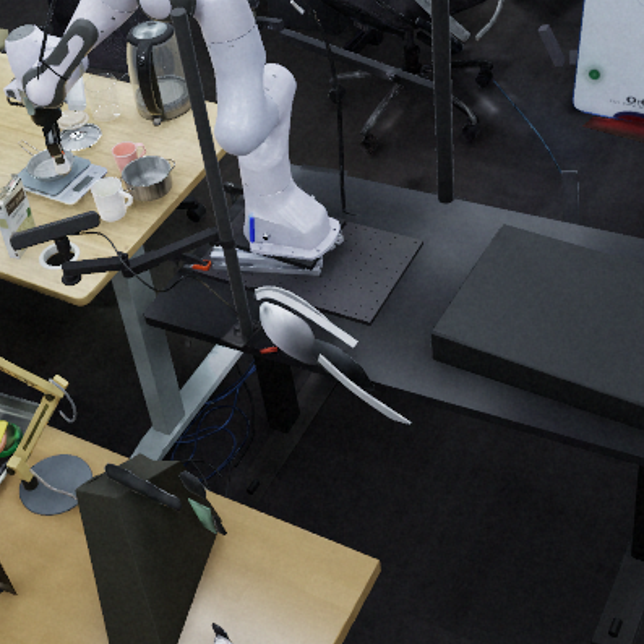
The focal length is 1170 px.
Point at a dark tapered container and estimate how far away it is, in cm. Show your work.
Location: (158, 558)
Edges: (138, 454), (178, 638)
Size in the image = sqrt((178 - 138)^2 + (638 - 454)^2) = 188 px
Physical size ≈ 32.3 cm
Depth = focal length * physical size / size in the image = 1170 * 32.3 / 188 = 201.0 cm
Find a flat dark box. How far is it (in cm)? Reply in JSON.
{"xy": [586, 323], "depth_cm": 230.8}
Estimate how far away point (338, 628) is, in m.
1.990
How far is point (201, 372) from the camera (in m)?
3.345
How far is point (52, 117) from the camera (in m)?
2.699
